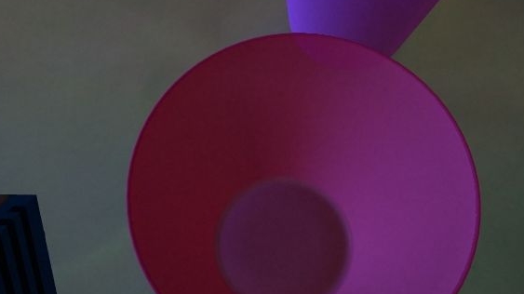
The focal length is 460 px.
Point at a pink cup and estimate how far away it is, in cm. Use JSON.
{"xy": [346, 225], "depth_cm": 17.8}
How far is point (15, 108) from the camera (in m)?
0.197
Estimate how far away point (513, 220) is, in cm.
17.9
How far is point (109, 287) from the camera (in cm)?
17.2
